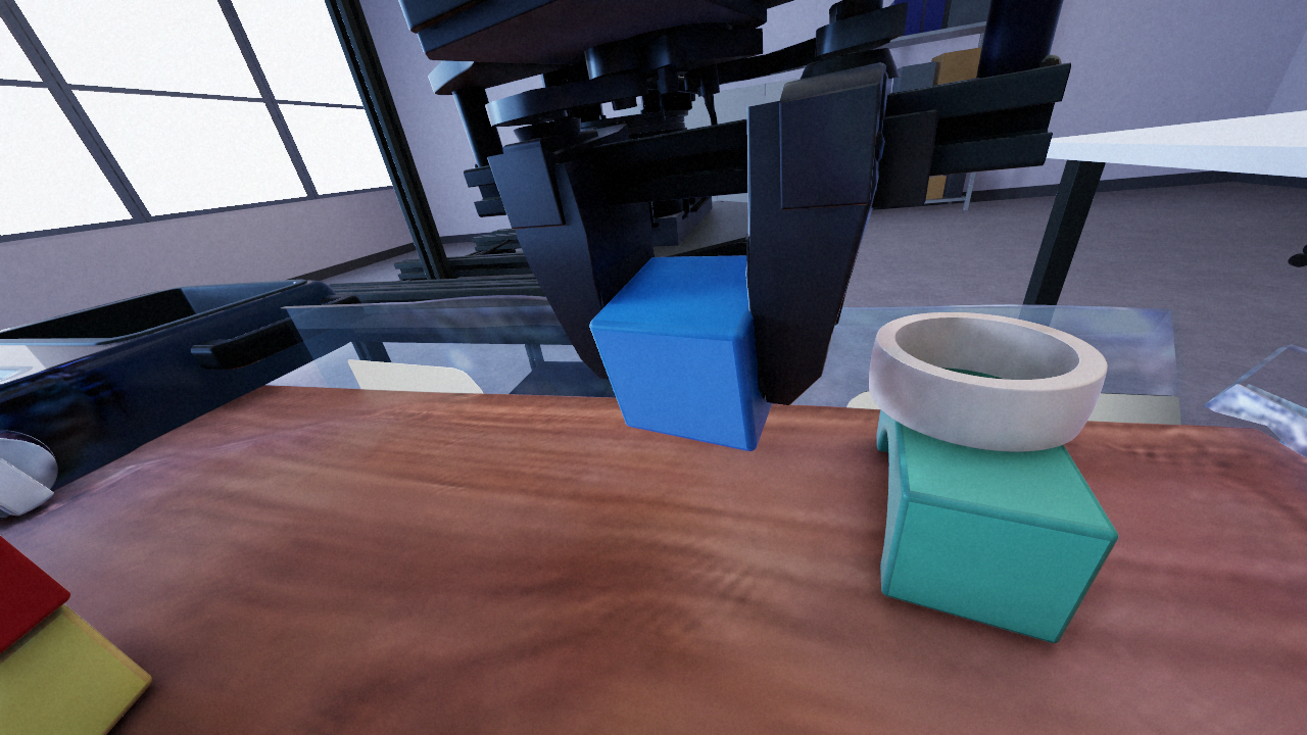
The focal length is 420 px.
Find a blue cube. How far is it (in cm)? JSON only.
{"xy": [673, 354], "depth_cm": 7.4}
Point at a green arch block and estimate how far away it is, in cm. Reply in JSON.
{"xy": [958, 544], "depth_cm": 7.8}
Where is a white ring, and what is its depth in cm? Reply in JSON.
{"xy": [1043, 413], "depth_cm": 7.8}
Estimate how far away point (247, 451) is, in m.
0.18
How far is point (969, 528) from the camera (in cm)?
7.5
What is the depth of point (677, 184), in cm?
7.1
